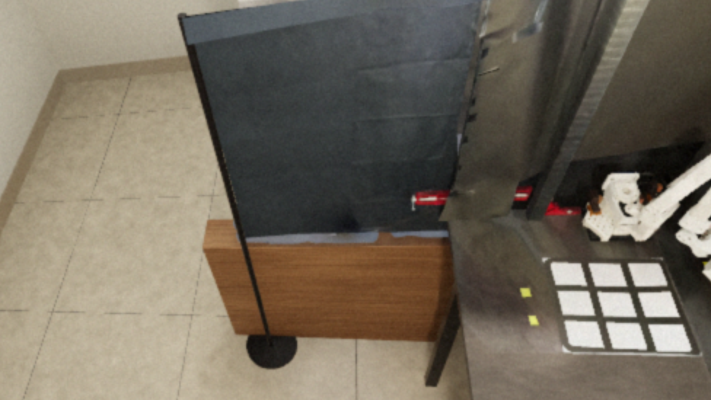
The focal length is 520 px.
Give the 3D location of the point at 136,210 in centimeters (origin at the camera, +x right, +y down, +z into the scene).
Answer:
(-98.4, 4.0, 219.7)

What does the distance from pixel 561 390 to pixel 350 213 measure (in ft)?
1.751

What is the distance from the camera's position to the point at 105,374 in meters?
1.690

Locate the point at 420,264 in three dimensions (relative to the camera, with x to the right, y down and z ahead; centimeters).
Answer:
(14.7, 17.7, 147.9)

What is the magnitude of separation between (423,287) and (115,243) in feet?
4.268

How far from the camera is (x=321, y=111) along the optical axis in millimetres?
1020

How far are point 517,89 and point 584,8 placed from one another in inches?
5.42

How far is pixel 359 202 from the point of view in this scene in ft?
4.058

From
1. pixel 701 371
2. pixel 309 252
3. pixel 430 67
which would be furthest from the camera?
pixel 309 252

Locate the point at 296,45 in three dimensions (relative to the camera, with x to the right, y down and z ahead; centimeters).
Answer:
(-11.0, -25.0, 90.6)

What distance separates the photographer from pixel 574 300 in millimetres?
1116

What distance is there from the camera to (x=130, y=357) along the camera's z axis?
174.1 centimetres

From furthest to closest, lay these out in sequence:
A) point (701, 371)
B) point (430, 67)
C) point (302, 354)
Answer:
point (302, 354)
point (701, 371)
point (430, 67)

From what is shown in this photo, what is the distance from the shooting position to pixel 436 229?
132.7 cm

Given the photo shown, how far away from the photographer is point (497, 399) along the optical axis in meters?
0.982

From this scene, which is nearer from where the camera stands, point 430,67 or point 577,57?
point 430,67

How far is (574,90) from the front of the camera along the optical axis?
3.596ft

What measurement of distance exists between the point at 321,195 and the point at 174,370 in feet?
3.180

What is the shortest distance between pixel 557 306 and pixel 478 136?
0.350 metres

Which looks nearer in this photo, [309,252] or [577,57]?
[577,57]

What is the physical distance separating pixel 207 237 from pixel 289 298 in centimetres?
34.9

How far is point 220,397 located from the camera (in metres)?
1.667
